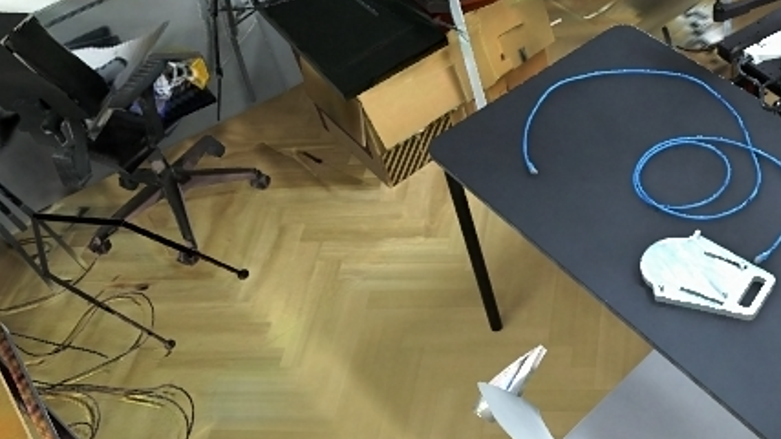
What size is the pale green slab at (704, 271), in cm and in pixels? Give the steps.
Real span ~ 28.6 cm
Opposite edges: (642, 258), (773, 286)
Span in the image = sqrt((773 - 642)**2 + (286 - 258)**2) = 134 px
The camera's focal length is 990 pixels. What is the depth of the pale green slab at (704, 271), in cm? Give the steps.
Depth = focal length * real span / span in the image = 990 * 28.6 / 134 = 211.3 cm
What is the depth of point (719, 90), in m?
2.49
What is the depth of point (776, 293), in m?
2.05
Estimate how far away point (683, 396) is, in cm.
229.1
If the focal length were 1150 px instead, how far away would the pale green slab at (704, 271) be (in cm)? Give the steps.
Depth = focal length * real span / span in the image = 1150 * 28.6 / 134 = 245.4 cm
